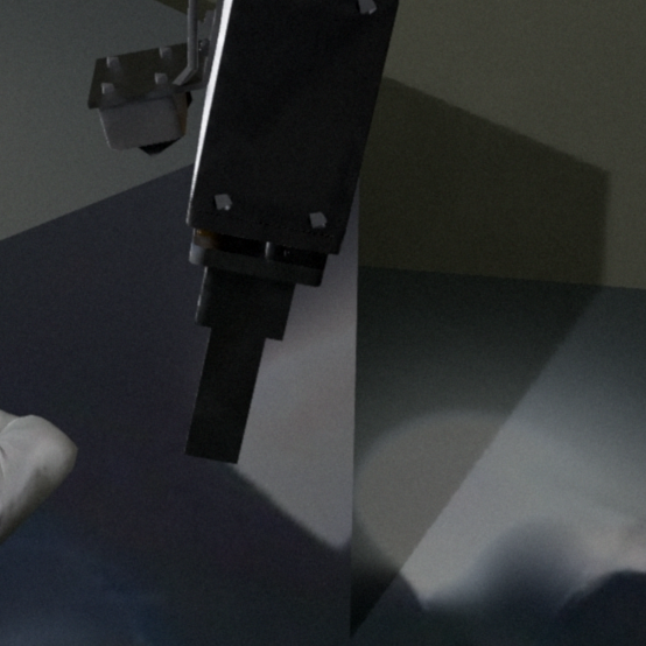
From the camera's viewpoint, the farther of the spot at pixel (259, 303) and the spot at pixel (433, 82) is the spot at pixel (433, 82).
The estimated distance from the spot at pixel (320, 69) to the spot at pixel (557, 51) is 1.6 m.
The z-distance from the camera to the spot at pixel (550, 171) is 2.7 m.
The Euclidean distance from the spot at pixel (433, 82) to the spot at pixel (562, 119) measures 0.1 m.
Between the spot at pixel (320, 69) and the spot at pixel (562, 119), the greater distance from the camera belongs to the spot at pixel (562, 119).
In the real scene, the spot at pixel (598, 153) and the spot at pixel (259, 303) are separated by 1.6 m, point to point.
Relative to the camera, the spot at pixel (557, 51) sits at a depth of 2.6 m.
